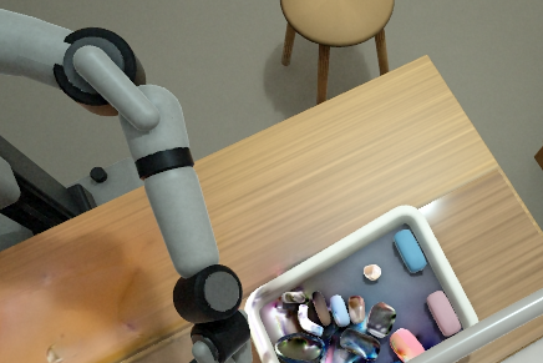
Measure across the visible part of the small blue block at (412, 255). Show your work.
Physical span: about 7.3 cm
Endpoints: (400, 230), (419, 270)
Span in the image = sqrt((419 - 400)^2 + (270 - 230)^2) = 44 px
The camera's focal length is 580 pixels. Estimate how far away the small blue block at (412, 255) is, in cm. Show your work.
Depth = focal length * physical span / span in the image = 580 * 7.3 / 44 = 96.2 cm
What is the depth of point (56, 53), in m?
0.63
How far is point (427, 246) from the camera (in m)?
0.96
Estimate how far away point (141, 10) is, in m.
2.05
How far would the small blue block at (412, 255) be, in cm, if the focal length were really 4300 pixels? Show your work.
Depth = focal length * physical span / span in the image = 4300 * 7.3 / 44 = 713.4 cm
